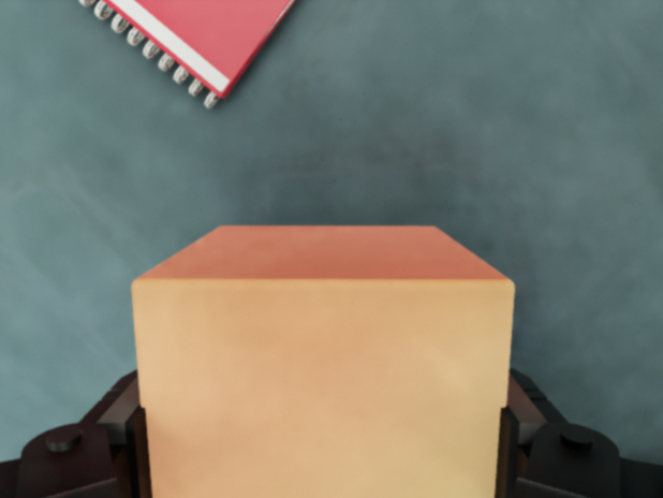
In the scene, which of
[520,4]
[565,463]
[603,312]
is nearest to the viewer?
[565,463]

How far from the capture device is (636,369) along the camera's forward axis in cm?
23.2

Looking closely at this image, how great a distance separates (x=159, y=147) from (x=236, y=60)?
0.166 ft

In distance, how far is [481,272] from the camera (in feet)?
0.306

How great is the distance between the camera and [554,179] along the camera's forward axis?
8.50 inches

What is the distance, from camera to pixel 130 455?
88 millimetres

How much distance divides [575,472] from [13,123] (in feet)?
0.786

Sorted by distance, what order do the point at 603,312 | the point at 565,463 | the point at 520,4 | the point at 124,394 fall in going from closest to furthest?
the point at 565,463, the point at 124,394, the point at 520,4, the point at 603,312

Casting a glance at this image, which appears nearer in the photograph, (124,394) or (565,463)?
(565,463)

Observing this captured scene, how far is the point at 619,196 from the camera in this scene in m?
0.217

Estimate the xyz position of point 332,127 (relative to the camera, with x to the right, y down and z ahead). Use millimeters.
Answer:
(0, -52, 213)

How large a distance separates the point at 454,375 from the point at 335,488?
0.032 metres

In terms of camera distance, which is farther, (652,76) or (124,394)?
(652,76)

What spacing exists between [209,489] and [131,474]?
0.049 ft

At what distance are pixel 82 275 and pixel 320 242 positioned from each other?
0.495ft

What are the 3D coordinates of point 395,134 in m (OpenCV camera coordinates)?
(0.027, -0.049, 0.213)

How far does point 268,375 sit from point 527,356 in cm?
17.7

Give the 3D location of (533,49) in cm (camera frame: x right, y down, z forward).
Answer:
(8.4, -8.3, 20.6)

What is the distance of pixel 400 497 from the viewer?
95mm

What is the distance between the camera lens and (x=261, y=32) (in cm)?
19.8

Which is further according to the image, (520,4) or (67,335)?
(67,335)

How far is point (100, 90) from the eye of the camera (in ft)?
0.695

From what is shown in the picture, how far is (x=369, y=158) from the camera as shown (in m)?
0.215
